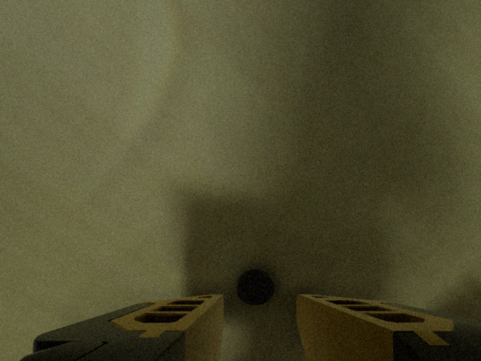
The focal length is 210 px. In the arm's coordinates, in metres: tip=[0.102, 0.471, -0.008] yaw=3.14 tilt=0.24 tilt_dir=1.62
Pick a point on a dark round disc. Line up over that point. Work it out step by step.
Dark round disc: pixel (256, 281)
Going straight down, the gripper lands at: (258, 292)
Offset right in the image ≈ -0.001 m
Offset up in the image ≈ 0.007 m
Image right, in the arm's axes = (cos(yaw), sin(yaw)) = (cos(3.14), sin(3.14)) = (-1.000, 0.002)
Image up, in the arm's axes = (-sin(yaw), cos(yaw)) = (-0.002, -1.000)
Move = offset right · image right + offset up · image up = -0.001 · (-1.000, 0.002) + 0.007 · (-0.002, -1.000) = (0.001, -0.007) m
Goal = tip + move = (0.102, 0.471) + (0.001, -0.007) = (0.103, 0.464) m
Distance to move = √(0.001² + (-0.007)²) = 0.007 m
Lined up before the move (within 0.02 m)? 0.007 < 0.02, so yes
